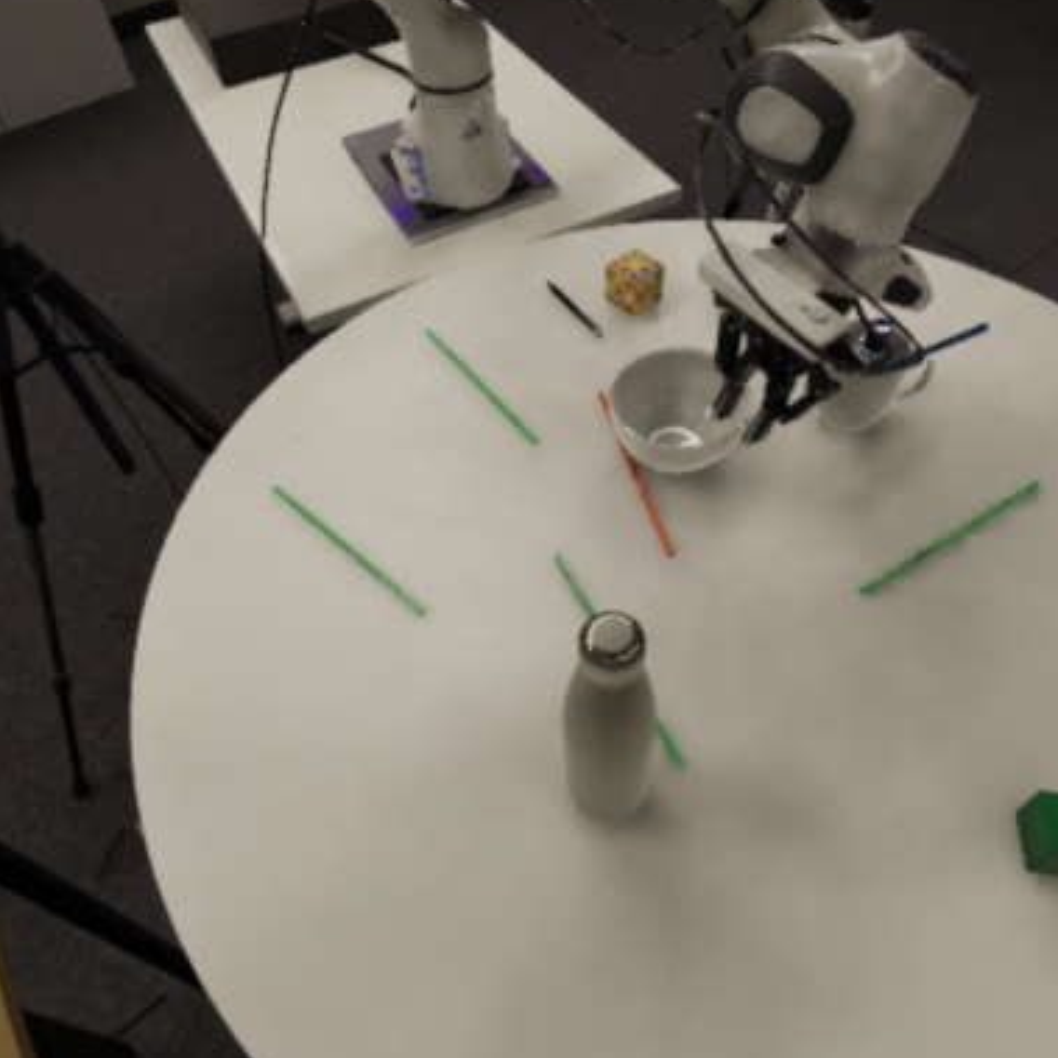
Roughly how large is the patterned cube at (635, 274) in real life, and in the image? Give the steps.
Actual size ≈ 8.6 cm
Opposite edges: (635, 248), (635, 314)
Size in pixels = 314 − 248 = 66 px
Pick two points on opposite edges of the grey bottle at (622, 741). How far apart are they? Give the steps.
Actual size ≈ 6.6 cm
Opposite edges: (563, 741), (656, 741)
Size in pixels = 656 − 563 = 93 px
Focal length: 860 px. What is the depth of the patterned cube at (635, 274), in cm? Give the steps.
Depth = focal length × actual size ÷ size in pixels = 860 × 8.6 ÷ 66 = 112.1 cm
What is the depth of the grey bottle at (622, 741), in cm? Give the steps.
Depth = focal length × actual size ÷ size in pixels = 860 × 6.6 ÷ 93 = 61.0 cm
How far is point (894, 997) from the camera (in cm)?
62.9
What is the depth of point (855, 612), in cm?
82.7
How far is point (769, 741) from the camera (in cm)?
75.4
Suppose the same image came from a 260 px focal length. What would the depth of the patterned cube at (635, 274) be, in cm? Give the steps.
Depth = focal length × actual size ÷ size in pixels = 260 × 8.6 ÷ 66 = 33.9 cm
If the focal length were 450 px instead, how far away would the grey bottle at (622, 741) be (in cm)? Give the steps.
Depth = focal length × actual size ÷ size in pixels = 450 × 6.6 ÷ 93 = 31.9 cm
